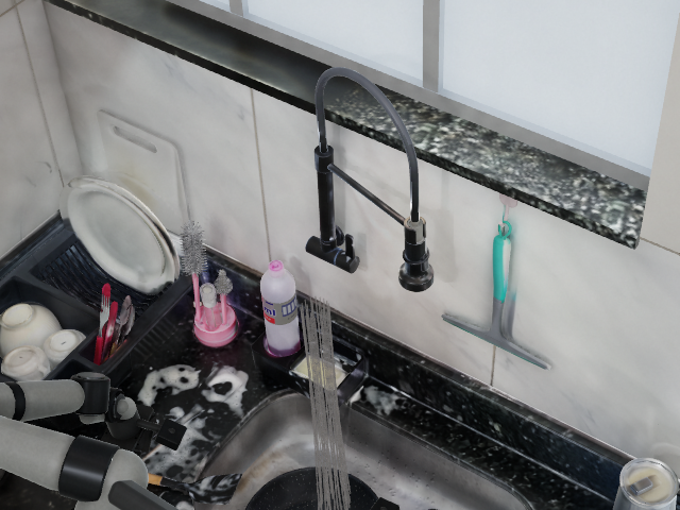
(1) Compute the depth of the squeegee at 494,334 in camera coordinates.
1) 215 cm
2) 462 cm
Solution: 1
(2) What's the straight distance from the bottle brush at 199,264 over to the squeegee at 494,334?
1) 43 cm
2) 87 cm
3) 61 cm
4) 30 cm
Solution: 3
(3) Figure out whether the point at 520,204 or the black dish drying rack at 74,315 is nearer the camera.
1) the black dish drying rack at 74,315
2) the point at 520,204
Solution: 2
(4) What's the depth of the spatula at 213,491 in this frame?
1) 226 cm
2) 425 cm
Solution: 1
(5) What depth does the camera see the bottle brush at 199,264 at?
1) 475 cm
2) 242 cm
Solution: 2
